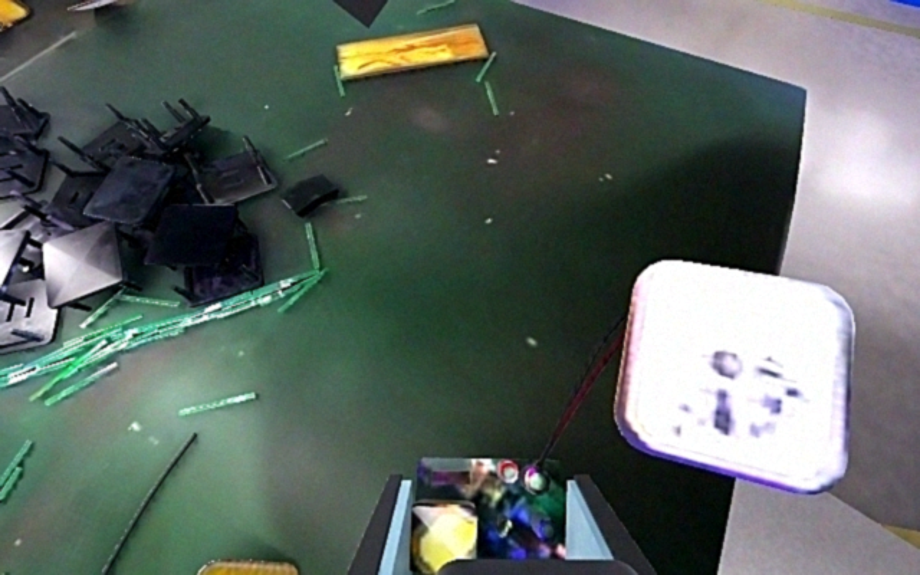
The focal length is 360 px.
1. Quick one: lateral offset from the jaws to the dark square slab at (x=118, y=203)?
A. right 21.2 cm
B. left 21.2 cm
B.
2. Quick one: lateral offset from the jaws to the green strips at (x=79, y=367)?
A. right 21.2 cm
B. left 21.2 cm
B.
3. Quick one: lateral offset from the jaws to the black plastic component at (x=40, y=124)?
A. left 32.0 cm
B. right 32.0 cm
A.
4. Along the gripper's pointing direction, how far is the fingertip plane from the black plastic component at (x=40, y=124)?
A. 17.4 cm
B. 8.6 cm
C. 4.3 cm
A.
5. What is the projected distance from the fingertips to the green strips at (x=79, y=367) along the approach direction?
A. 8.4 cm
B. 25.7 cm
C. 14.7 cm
A.
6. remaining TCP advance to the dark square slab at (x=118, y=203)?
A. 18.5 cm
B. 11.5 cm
B.
